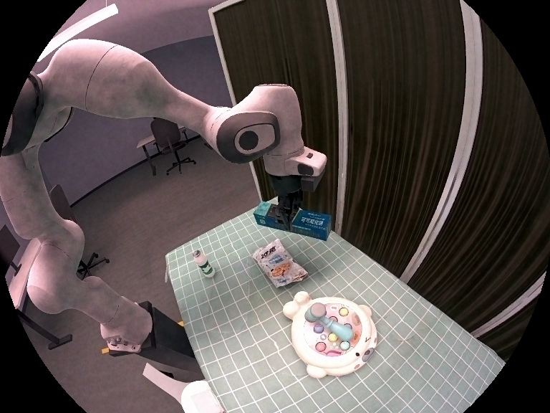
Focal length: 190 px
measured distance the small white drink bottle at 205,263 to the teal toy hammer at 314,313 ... 0.361 metres
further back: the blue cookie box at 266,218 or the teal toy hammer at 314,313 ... The blue cookie box
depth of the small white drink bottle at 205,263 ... 0.550 metres
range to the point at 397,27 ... 0.335 metres
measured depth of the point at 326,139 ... 0.812 metres
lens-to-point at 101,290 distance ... 0.305 metres
